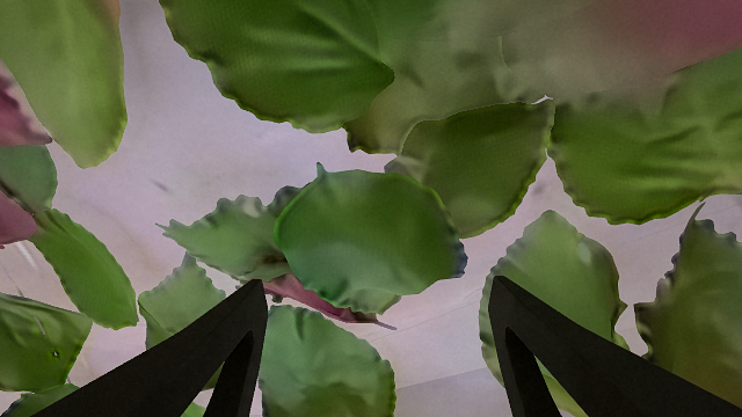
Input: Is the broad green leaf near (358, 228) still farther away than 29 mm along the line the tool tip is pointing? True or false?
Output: False.
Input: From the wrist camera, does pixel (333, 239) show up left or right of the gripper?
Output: Left.
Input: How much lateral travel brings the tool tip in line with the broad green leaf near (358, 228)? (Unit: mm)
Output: 6 mm to the left.
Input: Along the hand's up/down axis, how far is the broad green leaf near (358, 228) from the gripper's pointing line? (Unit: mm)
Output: 16 mm up.
